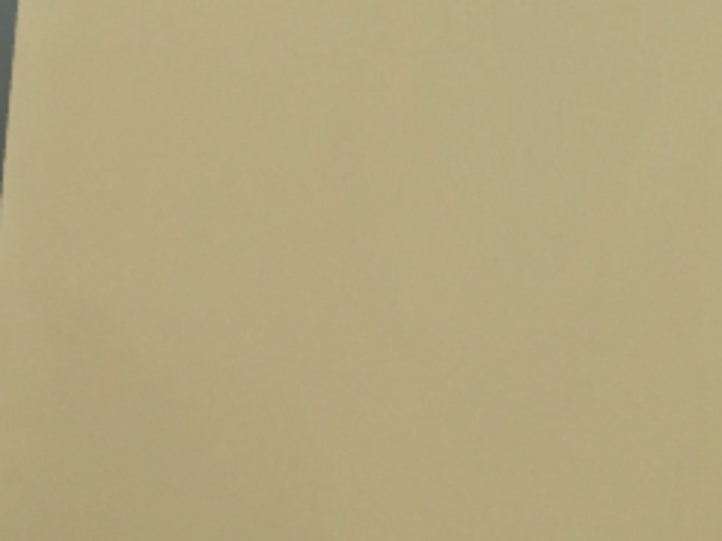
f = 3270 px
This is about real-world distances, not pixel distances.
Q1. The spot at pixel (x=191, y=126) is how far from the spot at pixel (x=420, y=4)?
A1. 39 mm

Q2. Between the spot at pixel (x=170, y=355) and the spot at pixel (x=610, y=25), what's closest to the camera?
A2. the spot at pixel (x=610, y=25)

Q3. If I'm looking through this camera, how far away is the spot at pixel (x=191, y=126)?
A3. 346 mm

